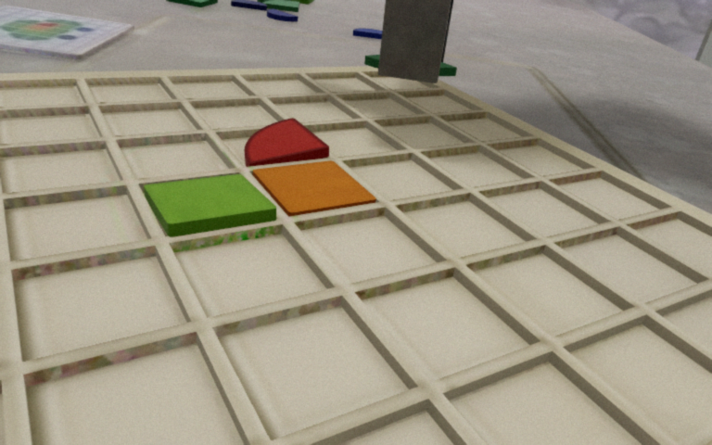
Operator: Is point [323, 314] more than 50 millimeters from where the picture was taken? Answer in JSON.
Robot: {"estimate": true}
Operator: Taking depth into account, what's the distance between point [219, 230] and point [83, 211], in mm? Answer in JSON.
Robot: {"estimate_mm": 34}
Operator: Point [286, 143] or the small pattern card located at [40, 34]: which one is nearer the camera? Answer in JSON.
Robot: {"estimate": "point [286, 143]"}
